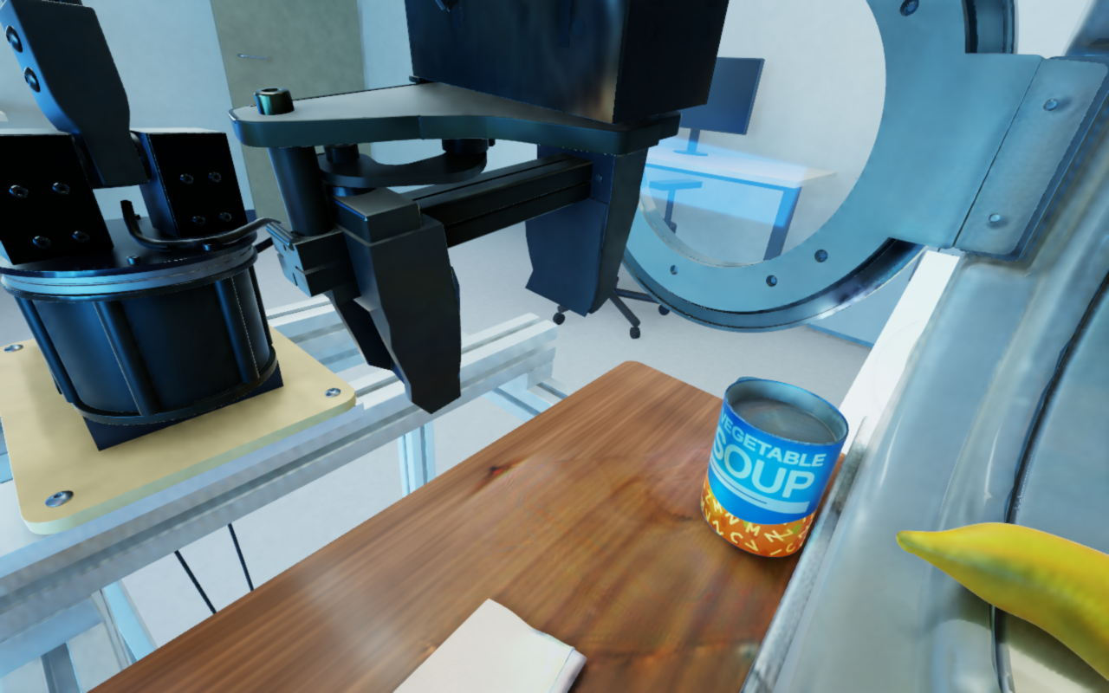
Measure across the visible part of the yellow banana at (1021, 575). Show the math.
Real size ≈ 2.5 cm
Edge pixels: (1000, 609), (1049, 533)
Apparent size = √((1049 - 1000)² + (609 - 533)²) = 90 px
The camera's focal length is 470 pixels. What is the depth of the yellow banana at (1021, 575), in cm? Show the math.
Distance = focal length × real size / apparent size = 470 × 2.5 / 90 = 13.1 cm
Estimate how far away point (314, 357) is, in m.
0.485
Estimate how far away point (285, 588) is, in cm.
23.6
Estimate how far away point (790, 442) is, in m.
0.242
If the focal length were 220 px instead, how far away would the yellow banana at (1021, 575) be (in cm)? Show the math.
Distance = focal length × real size / apparent size = 220 × 2.5 / 90 = 6.1 cm
